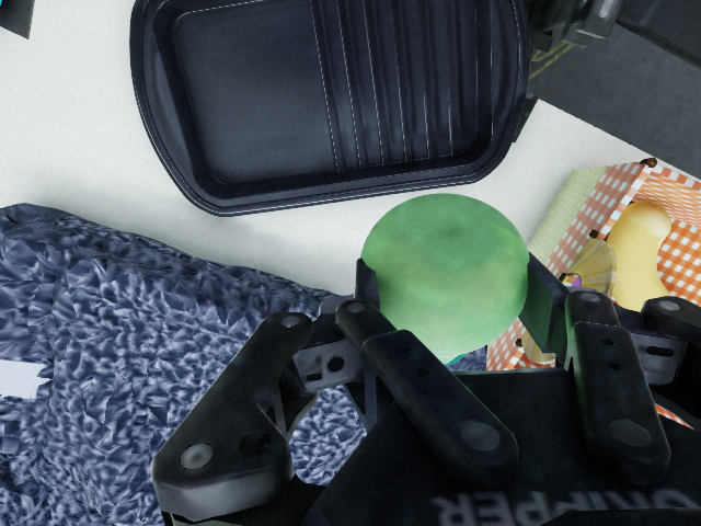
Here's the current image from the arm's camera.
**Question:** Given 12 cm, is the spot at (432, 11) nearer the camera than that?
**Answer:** No

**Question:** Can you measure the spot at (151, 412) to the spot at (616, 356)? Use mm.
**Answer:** 336 mm

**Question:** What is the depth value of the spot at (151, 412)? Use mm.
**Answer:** 338 mm

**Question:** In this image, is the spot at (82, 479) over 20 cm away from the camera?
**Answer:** Yes

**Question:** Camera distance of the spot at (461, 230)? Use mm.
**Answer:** 151 mm

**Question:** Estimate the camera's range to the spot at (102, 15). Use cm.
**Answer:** 29.8 cm

